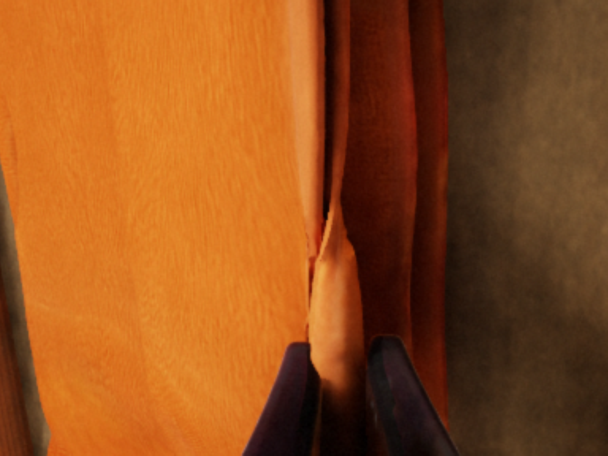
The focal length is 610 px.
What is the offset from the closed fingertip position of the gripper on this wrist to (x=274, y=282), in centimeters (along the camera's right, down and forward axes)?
(-1.2, -1.5, 0.4)

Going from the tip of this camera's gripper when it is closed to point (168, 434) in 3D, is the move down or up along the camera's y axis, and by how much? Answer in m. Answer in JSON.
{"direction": "down", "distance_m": 0.037}

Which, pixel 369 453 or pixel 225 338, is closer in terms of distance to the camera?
pixel 369 453

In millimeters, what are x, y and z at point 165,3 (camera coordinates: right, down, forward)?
(-27, -44, 120)

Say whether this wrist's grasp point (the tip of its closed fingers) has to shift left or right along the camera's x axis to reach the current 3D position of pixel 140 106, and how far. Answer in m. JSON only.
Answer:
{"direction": "left", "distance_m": 0.044}

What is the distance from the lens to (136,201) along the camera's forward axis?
156 mm

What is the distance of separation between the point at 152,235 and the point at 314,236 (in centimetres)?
6.0

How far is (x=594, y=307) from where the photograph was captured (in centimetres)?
13.8

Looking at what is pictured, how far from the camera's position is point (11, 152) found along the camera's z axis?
0.21 meters

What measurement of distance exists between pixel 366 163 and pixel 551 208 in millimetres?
44

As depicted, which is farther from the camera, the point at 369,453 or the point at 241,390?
the point at 241,390

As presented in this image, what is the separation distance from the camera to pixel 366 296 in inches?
6.07

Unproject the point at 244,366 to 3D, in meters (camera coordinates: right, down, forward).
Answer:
(-0.012, 0.028, 0.126)

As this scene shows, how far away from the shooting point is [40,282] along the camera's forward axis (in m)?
0.22

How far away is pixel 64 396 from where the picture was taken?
0.23m

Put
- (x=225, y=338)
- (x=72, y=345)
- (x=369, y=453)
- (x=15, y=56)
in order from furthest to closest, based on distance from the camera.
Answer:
1. (x=72, y=345)
2. (x=15, y=56)
3. (x=225, y=338)
4. (x=369, y=453)

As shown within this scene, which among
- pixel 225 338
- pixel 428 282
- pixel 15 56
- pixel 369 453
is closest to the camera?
pixel 369 453

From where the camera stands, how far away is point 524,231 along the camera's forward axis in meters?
0.14

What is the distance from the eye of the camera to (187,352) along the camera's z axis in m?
0.15

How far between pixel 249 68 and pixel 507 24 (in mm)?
66

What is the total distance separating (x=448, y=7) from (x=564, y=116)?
3.6 centimetres

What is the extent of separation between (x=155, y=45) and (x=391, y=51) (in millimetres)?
50

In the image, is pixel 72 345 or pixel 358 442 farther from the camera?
pixel 72 345

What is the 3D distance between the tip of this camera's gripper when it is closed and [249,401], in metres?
0.03

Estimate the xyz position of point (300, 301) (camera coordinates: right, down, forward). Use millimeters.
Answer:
(-1, 13, 110)

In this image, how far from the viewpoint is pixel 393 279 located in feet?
0.47

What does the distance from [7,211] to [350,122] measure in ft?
0.56
